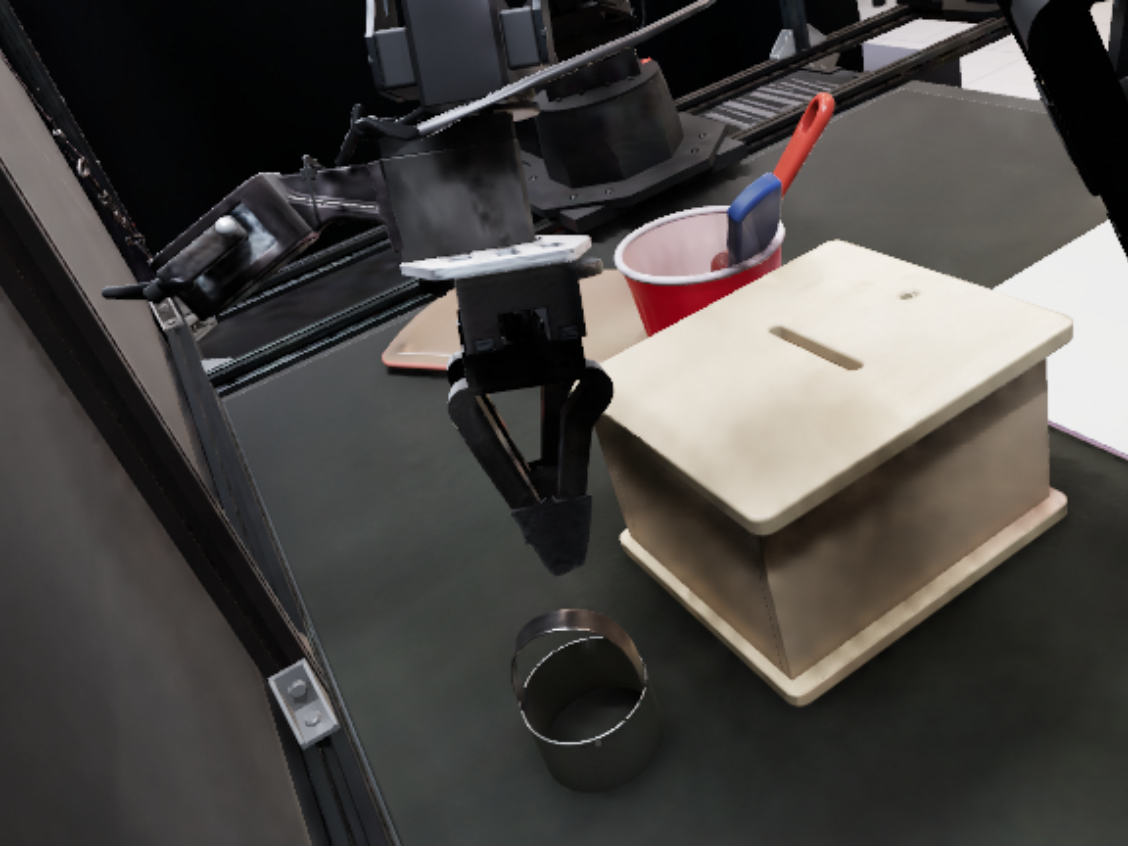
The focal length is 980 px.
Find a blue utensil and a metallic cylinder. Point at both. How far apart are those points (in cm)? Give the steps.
Blue utensil: at (760, 204), depth ≈ 47.8 cm
Metallic cylinder: at (541, 700), depth ≈ 42.6 cm
Difference in the image plane ≈ 24.9 cm
Depth difference = 47.8 − 42.6 = 5.2 cm
Straight-line distance = √(difference in the image plane² + depth difference²) = √(24.9² + 5.2²) = 25.4 cm
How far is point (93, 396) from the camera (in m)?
0.358
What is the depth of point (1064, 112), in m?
0.157
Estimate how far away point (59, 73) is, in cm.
82.8
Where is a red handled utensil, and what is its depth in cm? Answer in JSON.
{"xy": [815, 128], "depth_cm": 51.7}
